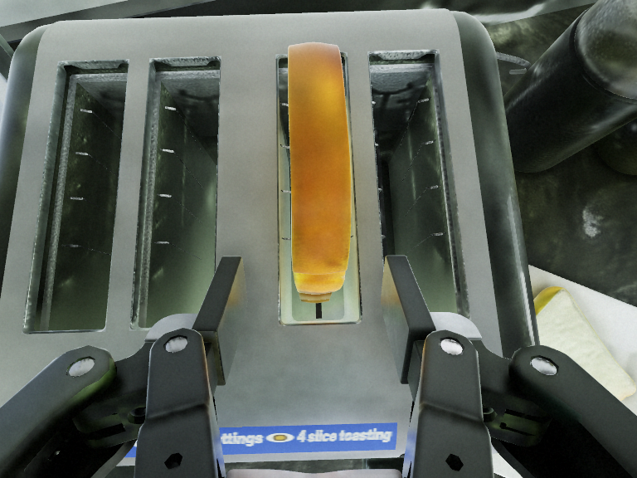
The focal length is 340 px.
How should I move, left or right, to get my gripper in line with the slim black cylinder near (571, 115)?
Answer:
right
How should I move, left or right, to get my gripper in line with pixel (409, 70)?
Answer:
right
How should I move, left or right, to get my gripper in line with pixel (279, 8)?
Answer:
left
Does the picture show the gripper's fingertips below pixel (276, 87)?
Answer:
yes
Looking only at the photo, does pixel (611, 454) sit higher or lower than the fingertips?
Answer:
lower
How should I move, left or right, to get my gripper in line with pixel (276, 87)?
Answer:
left
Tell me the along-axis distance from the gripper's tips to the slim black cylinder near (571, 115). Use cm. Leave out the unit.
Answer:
17.6
